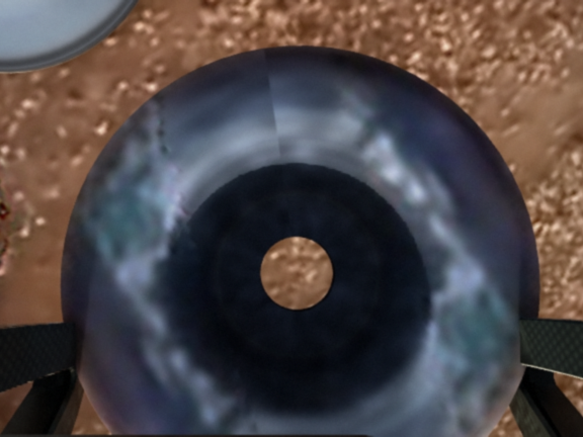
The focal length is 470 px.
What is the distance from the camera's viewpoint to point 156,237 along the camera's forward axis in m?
0.092

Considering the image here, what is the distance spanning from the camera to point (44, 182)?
148mm

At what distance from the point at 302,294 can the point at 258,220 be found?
0.070m

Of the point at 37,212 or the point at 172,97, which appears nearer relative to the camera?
the point at 172,97

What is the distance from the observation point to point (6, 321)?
0.153m

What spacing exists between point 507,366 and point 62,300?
88 millimetres

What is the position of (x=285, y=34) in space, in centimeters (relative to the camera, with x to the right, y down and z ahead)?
(-0.2, -5.7, 14.7)

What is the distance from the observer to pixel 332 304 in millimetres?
99

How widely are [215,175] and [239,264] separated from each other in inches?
0.76

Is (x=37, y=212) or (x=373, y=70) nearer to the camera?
(x=373, y=70)

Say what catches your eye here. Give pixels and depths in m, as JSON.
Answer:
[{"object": "small grinding disc", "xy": [186, 259], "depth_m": 0.095}]

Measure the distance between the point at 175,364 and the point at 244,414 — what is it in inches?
0.64

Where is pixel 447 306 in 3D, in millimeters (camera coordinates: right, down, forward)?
(30, 17, 94)

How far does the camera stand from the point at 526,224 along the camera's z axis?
0.316 ft

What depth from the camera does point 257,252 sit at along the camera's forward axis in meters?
0.099

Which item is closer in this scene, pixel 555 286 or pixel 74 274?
pixel 74 274

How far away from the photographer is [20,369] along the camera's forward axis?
6.9 centimetres

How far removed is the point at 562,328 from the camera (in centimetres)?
8.1
